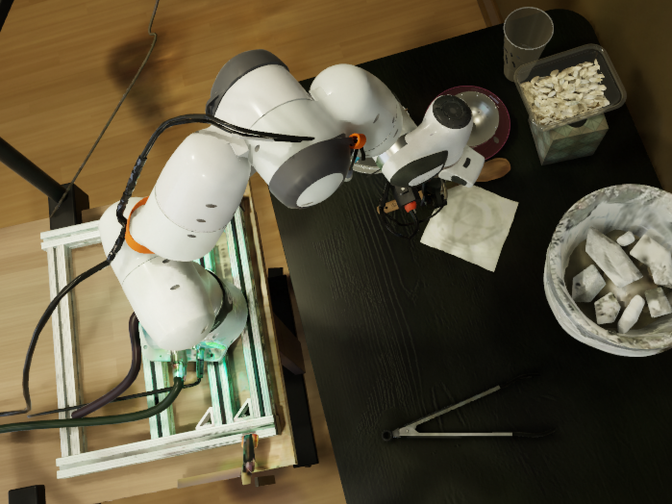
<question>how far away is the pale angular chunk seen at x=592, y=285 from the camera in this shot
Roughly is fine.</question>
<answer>It's 1.3 m away.</answer>
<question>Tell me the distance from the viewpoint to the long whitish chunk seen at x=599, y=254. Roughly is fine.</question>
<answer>It's about 1.3 m away.</answer>
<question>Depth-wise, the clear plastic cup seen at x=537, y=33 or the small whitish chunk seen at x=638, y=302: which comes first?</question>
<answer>Should be the small whitish chunk.</answer>
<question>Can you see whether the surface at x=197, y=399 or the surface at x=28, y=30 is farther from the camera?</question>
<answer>That would be the surface at x=28, y=30.</answer>
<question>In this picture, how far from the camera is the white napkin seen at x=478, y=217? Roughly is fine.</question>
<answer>Looks like 1.5 m.</answer>
